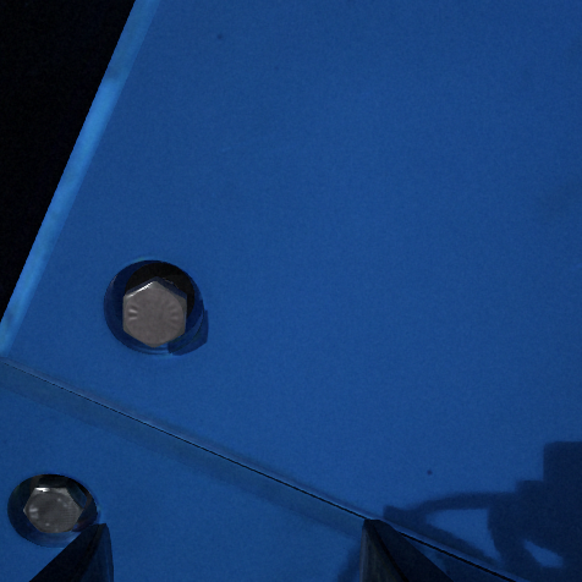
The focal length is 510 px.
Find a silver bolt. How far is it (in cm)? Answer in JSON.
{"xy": [163, 317], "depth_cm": 19.6}
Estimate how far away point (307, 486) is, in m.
0.23
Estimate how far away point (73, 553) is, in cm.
7.8
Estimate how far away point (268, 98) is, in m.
0.19
